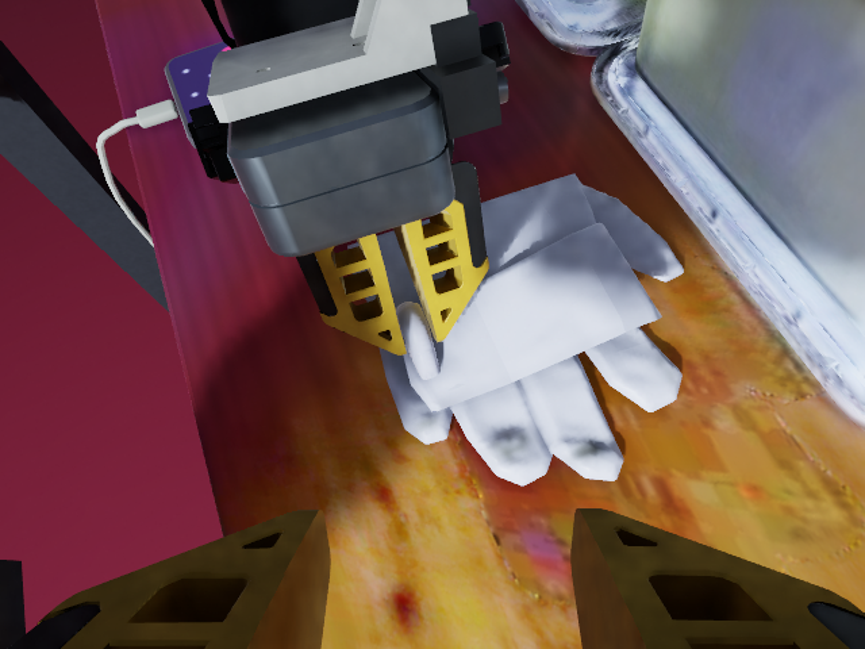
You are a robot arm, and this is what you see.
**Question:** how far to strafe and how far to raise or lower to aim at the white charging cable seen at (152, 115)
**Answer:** Left by 16.3 cm, up by 4.0 cm

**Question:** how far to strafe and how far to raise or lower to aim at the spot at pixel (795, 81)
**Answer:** Right by 12.7 cm, up by 6.2 cm

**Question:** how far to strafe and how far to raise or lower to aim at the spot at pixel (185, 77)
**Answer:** Left by 15.0 cm, up by 5.8 cm

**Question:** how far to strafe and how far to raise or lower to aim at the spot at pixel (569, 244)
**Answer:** Right by 4.8 cm, up by 0.2 cm

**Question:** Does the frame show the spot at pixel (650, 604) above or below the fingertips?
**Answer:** Below

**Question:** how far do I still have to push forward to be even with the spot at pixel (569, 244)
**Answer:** ~14.3 cm

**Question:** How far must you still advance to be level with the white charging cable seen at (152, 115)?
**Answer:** ~24.3 cm

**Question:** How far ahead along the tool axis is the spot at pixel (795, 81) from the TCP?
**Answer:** ~15.5 cm

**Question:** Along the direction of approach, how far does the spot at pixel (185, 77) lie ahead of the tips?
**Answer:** ~26.4 cm

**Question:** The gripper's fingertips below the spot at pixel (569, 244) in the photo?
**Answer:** Yes

